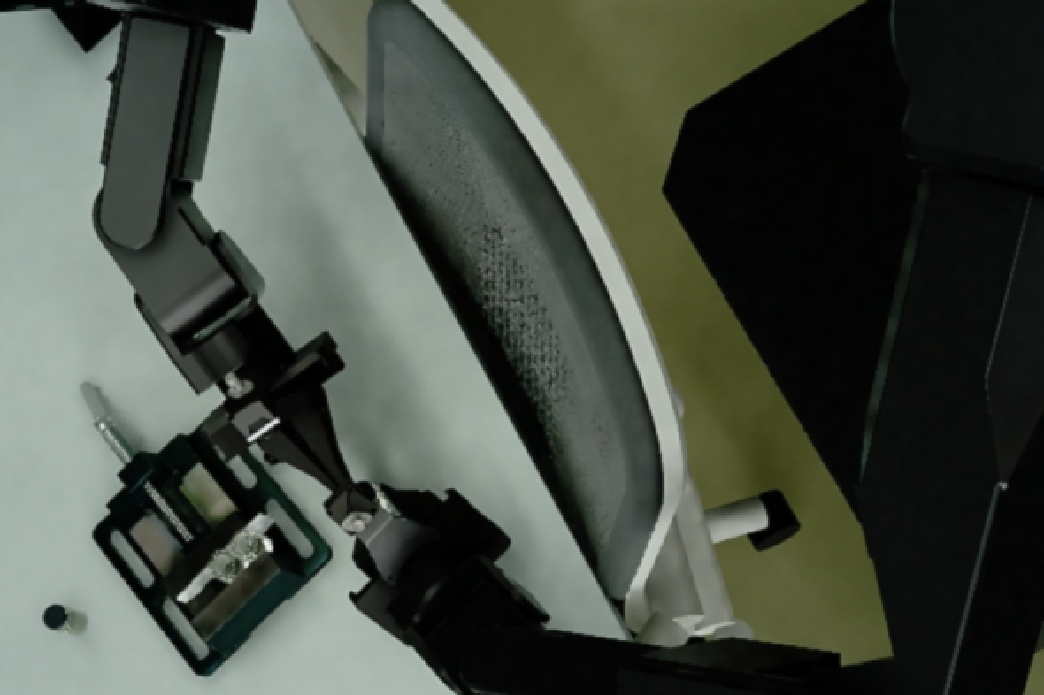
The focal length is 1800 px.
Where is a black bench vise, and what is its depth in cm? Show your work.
Location: (230, 612)
Opposite edges: (109, 560), (226, 462)
Size in pixels = √((226 - 109)² + (560 - 462)²) = 153 px
True size ≈ 11.7 cm
Distance from the camera = focal length · true size / size in pixels = 1800 · 11.7 / 153 = 137.6 cm
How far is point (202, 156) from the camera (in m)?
1.23
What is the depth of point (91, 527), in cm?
138.1
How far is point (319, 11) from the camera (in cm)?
166.4
